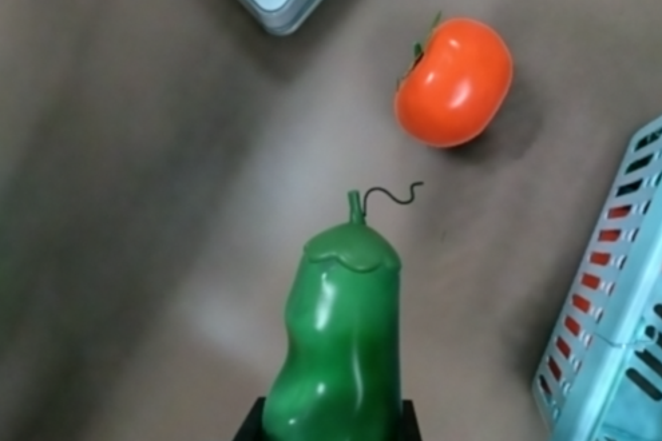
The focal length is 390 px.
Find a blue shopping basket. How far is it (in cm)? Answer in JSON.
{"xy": [573, 417], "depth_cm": 18.0}
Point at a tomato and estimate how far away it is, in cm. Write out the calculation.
Pixel: (429, 107)
Edges: (411, 63), (499, 105)
Size in the image = sqrt((499 - 411)**2 + (105 - 63)**2) = 98 px
Real size ~ 6.6 cm
Distance from the camera = focal length * real size / size in the image = 390 * 6.6 / 98 = 26.3 cm
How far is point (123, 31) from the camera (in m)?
0.386
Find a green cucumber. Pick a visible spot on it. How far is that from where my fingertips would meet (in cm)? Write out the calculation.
Where the fingertips would meet: pixel (335, 424), depth ~ 15.3 cm
Green cucumber: pixel (310, 426), depth ~ 11.7 cm
Ahead = object depth - fingertip depth = 11.7 - 15.3 = -3.6 cm
Right of the fingertips ~ -0.5 cm
Down from the fingertips ~ -1.4 cm
Distance = sqrt(ahead**2 + right**2 + down**2) = sqrt((-3.6)**2 + (-0.5)**2 + (-1.4)**2) = 3.9 cm
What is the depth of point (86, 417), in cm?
42.4
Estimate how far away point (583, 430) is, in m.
0.175
